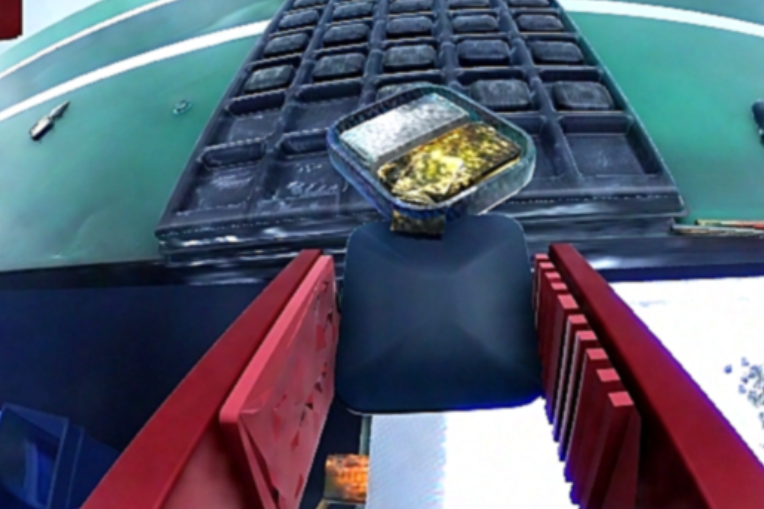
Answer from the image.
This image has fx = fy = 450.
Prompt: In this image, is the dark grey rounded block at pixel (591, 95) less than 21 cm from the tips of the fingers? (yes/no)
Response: no

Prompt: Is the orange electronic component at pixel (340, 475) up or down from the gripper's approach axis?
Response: Go down.

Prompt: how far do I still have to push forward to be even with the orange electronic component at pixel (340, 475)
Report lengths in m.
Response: Approximately 0.125 m.

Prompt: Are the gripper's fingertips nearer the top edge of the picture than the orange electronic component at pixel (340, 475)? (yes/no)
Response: Yes.

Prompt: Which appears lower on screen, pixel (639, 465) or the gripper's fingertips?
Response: Pixel (639, 465) is lower in the picture.

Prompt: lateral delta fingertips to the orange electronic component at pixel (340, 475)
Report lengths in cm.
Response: 6.4 cm to the left, more or less.

